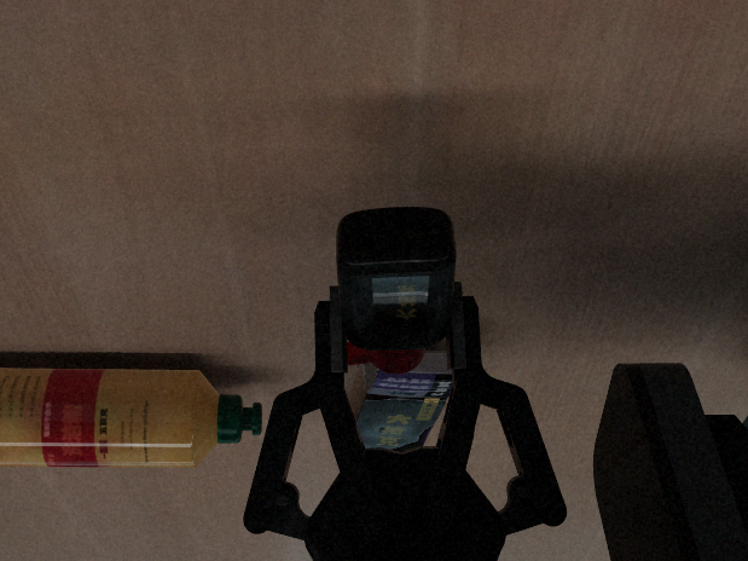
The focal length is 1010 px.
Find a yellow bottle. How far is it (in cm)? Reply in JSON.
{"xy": [112, 400], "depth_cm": 60.2}
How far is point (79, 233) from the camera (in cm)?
51.8
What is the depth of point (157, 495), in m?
0.822
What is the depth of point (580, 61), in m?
0.419
